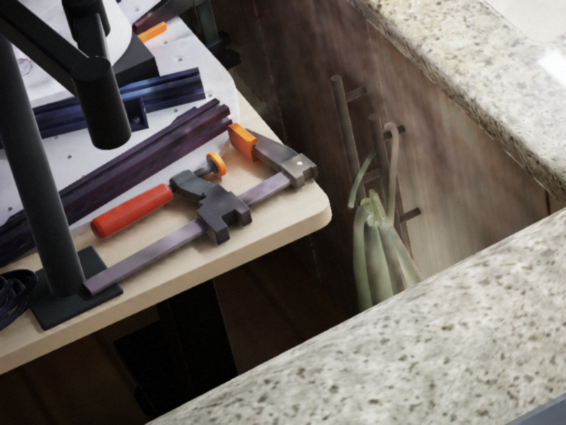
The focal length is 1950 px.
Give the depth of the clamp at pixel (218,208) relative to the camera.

approx. 1.9 metres

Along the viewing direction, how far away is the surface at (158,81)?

approx. 2.0 metres

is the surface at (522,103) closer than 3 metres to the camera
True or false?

true

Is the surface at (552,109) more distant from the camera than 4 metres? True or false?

false

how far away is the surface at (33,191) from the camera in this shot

approx. 1.8 metres

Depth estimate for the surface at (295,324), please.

approx. 2.9 metres

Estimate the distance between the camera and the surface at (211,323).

approx. 2.3 metres

